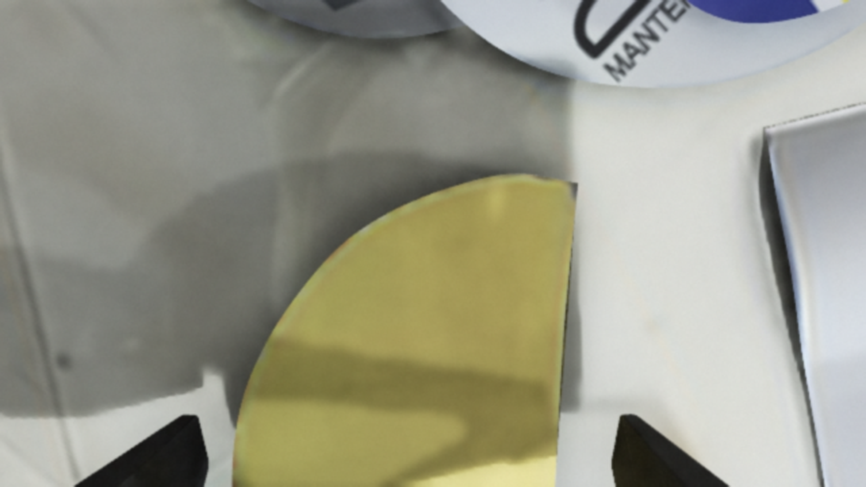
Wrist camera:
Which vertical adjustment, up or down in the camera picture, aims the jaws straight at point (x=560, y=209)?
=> up
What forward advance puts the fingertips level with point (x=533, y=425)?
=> 0.007 m
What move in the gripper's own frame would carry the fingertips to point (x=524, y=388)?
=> right 0.024 m, up 0.005 m, forward 0.008 m
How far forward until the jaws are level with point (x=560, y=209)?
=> 0.017 m
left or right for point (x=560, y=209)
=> right
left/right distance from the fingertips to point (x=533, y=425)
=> right 0.026 m
